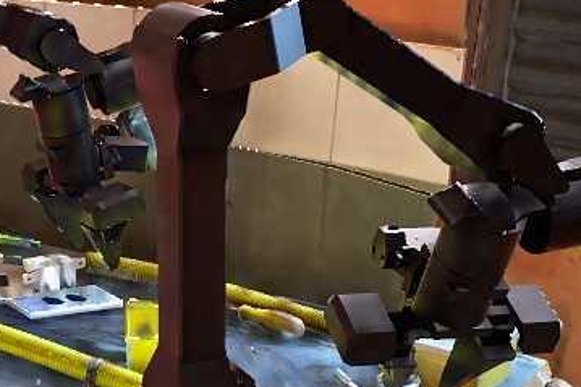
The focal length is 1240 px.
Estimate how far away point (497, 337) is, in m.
1.00
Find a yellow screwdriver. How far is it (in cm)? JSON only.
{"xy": [293, 324], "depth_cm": 130.6}
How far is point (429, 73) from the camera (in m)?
0.84
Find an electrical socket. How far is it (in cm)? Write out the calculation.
Pixel: (54, 277)
Endpoints: (22, 272), (76, 272)
Apparent size = 76 - 22 = 54 px
Actual size ≈ 6.2 cm
Depth = focal length · actual size / apparent size = 1240 · 6.2 / 54 = 142.4 cm
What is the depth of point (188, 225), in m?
0.80
